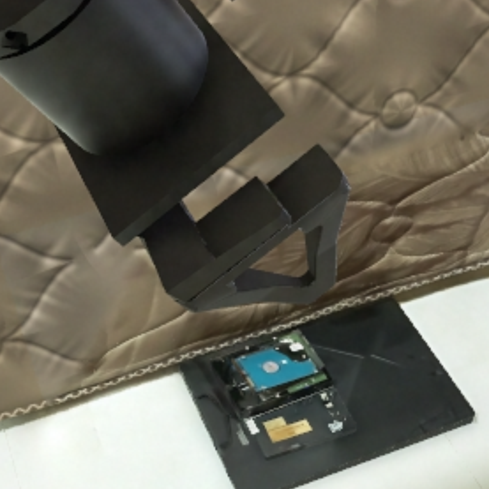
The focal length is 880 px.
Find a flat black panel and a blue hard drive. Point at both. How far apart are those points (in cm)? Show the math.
Flat black panel: pixel (387, 369), depth ≈ 133.7 cm
Blue hard drive: pixel (263, 369), depth ≈ 130.5 cm
Offset in the image plane ≈ 19.0 cm
Depth offset = 133.7 − 130.5 = 3.2 cm
Distance = √(offset in the image plane² + depth offset²) = √(19.0² + 3.2²) = 19.3 cm
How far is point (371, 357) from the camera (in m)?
1.355
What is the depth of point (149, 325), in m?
1.290
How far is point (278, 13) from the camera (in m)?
1.059
